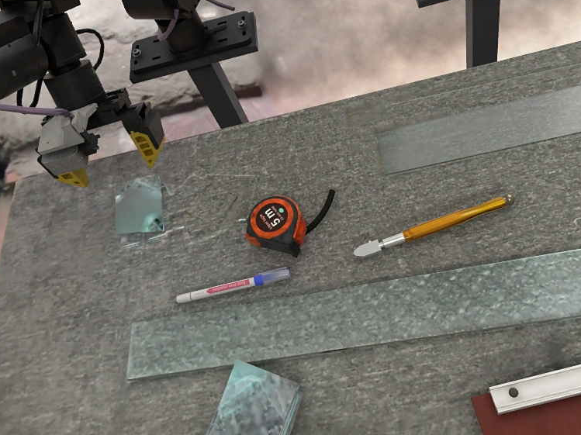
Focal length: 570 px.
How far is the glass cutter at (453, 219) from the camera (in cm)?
62.0
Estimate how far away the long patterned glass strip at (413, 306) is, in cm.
60.6
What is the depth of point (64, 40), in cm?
63.0
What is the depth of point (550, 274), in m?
0.579
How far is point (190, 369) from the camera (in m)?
0.619
